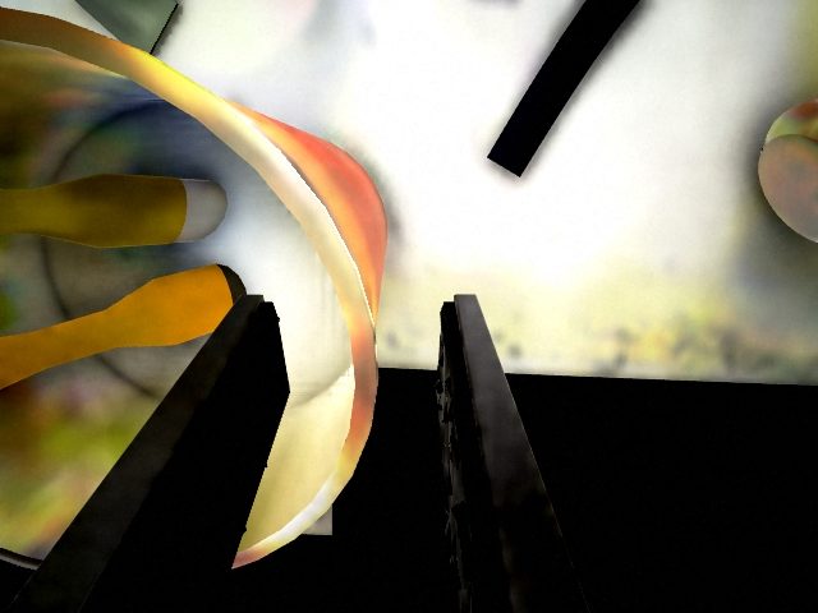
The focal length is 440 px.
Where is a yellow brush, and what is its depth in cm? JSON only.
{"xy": [56, 213], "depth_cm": 9.4}
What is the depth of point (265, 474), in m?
0.121
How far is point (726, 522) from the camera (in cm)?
27.6
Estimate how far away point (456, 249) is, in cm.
21.1
